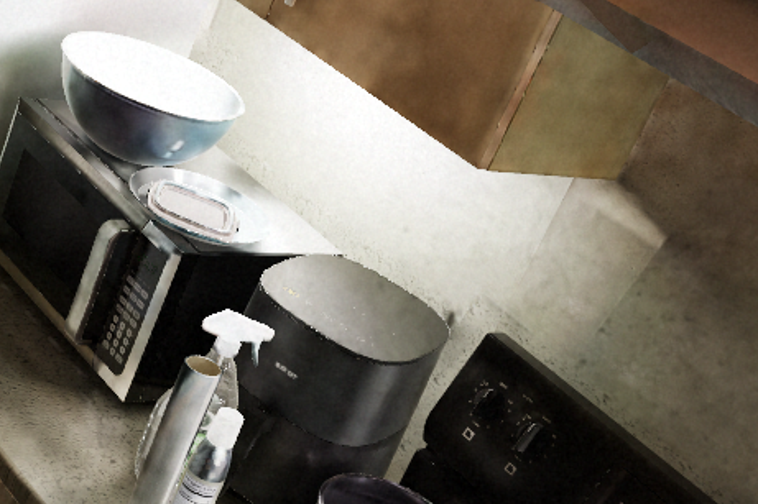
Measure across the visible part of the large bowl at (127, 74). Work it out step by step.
Physical size ≈ 24.9 cm
Opposite edges: (62, 63), (218, 141)
Apparent size = √((218 - 62)² + (141 - 63)²) = 174 px
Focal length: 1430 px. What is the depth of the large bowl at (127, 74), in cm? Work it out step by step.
Distance = focal length × physical size / apparent size = 1430 × 24.9 / 174 = 204.6 cm
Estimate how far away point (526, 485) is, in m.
1.825
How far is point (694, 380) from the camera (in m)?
1.769
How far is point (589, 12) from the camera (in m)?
1.359
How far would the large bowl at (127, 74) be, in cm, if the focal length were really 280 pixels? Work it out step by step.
Distance = focal length × physical size / apparent size = 280 × 24.9 / 174 = 40.1 cm
